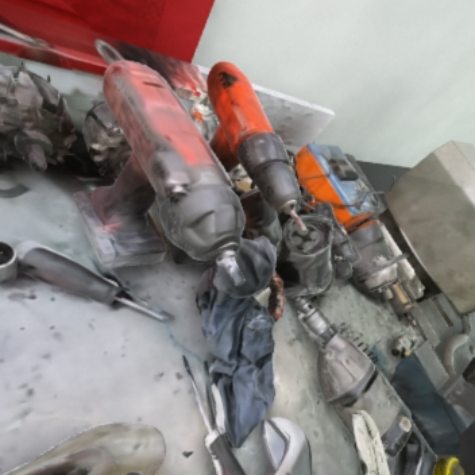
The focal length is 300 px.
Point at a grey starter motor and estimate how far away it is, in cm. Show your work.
Pixel: (373, 270)
Endpoints: (361, 285), (383, 230)
Apparent size = √((383 - 361)² + (285 - 230)²) = 59 px
Actual size ≈ 12.2 cm
Distance from the camera = focal length × actual size / apparent size = 300 × 12.2 / 59 = 62.0 cm
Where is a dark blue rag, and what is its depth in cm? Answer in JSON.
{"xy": [243, 369], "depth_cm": 39.9}
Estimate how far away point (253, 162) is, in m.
0.301
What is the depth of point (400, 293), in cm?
68.1
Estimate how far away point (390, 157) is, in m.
1.190
